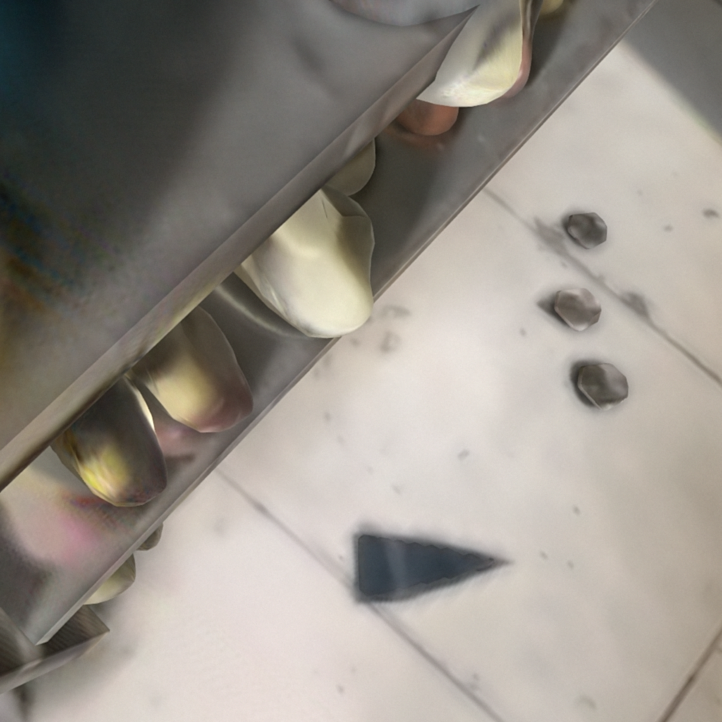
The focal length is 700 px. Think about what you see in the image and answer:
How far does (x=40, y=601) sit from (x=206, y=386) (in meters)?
0.14

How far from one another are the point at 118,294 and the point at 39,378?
24mm

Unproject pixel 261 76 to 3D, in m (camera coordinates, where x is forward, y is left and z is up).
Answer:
(0.166, 0.024, 0.068)

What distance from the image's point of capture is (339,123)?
165 mm

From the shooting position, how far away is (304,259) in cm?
33.5

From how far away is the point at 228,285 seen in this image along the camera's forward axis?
0.39 meters

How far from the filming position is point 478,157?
43.3cm

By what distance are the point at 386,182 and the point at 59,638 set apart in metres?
0.32

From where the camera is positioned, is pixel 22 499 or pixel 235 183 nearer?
pixel 235 183

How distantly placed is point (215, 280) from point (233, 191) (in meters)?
0.02

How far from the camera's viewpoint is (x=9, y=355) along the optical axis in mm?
148

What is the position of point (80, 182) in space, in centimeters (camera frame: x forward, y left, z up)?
(15.7, 6.3, 4.0)

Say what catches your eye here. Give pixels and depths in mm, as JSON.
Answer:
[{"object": "dark triangular wedge", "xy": [390, 570], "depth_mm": 499}]

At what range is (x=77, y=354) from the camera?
150mm

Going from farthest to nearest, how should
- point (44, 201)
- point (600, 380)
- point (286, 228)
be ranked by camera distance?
1. point (600, 380)
2. point (286, 228)
3. point (44, 201)

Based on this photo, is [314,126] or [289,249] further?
[289,249]

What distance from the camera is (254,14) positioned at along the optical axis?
0.17m

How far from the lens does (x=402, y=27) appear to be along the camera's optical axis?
17.2 cm
